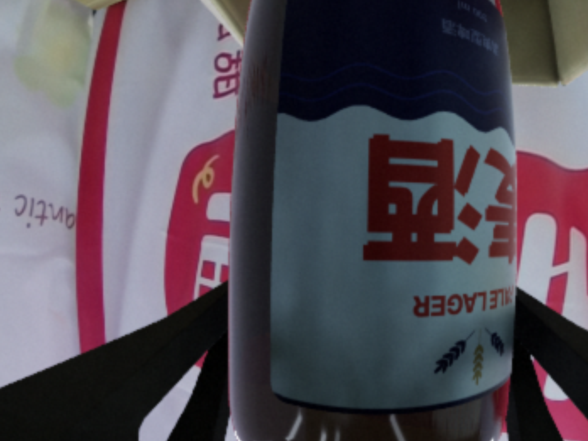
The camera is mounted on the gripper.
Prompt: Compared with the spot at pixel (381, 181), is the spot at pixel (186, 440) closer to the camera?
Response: No.

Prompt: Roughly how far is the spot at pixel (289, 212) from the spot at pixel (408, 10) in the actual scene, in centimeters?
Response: 4.4

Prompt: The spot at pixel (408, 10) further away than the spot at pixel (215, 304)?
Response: No.

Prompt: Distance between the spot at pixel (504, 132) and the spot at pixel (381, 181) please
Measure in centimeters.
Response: 3.2

